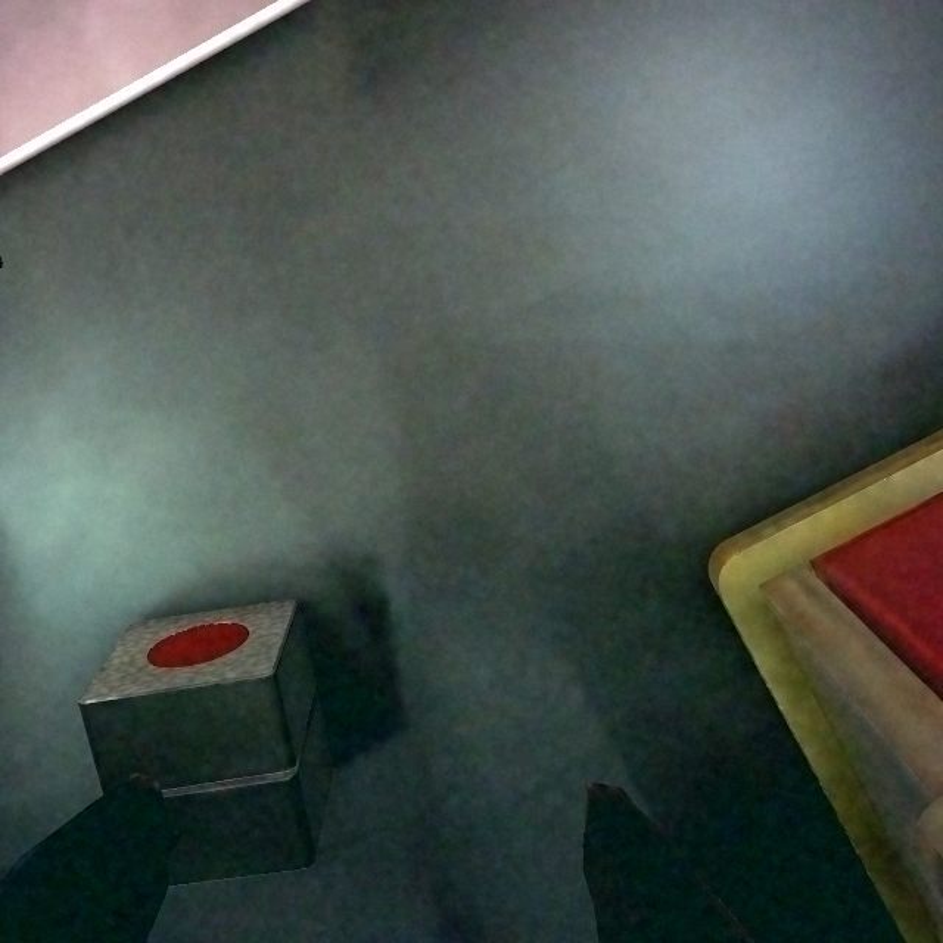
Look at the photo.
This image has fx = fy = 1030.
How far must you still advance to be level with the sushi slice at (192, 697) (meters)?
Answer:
Approximately 0.034 m.
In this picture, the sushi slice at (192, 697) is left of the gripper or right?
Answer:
Left.
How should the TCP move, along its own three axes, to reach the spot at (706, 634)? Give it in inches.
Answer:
2.6 in right, 0.6 in down, 2.8 in forward.
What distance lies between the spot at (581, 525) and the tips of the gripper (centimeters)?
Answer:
Approximately 8.5 cm.
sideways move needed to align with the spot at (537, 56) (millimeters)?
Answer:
26 mm right.
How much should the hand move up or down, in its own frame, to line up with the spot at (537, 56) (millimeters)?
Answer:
102 mm up.
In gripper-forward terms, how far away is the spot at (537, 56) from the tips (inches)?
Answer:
Approximately 3.5 in.
